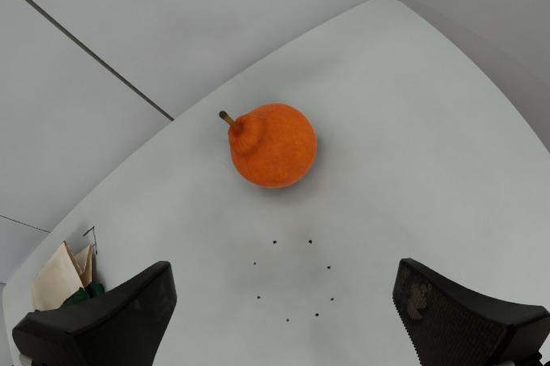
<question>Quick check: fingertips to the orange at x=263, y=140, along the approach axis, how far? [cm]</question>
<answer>12.8 centimeters</answer>
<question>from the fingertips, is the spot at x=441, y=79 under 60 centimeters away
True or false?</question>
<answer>true</answer>
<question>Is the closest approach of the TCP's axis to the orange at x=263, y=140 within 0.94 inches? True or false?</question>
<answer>false</answer>
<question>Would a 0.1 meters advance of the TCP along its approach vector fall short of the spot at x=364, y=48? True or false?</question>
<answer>true</answer>
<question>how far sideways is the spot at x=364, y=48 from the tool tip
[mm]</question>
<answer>right by 103 millimeters</answer>
